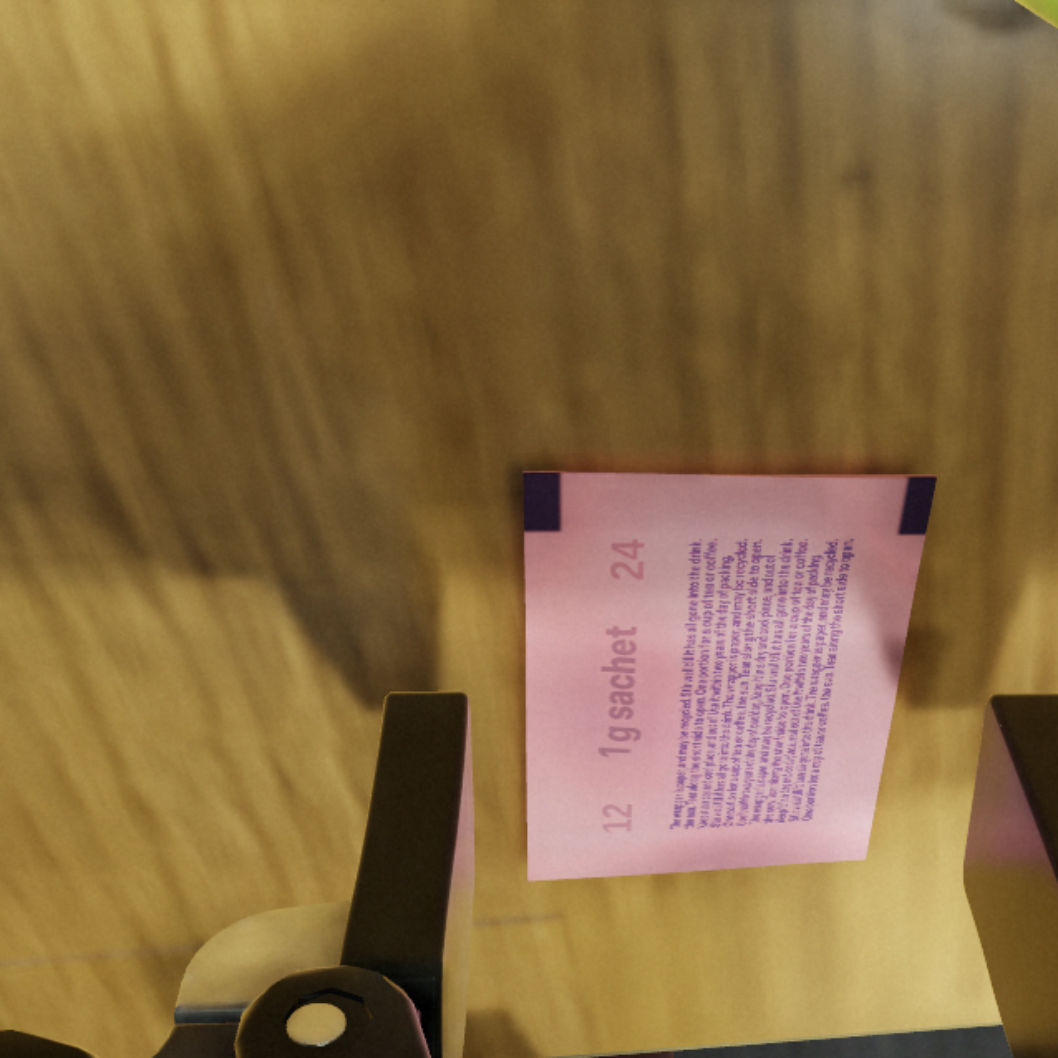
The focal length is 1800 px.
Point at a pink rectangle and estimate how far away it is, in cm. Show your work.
Pixel: (680, 742)
Edges: (526, 675), (898, 675)
Size in the image = 898 − 526 = 372 px
Actual size ≈ 3.4 cm
Depth = focal length × actual size ÷ size in the image = 1800 × 3.4 ÷ 372 = 16.5 cm
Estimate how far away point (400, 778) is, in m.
0.143
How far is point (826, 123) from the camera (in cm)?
13.0
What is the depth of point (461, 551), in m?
0.158
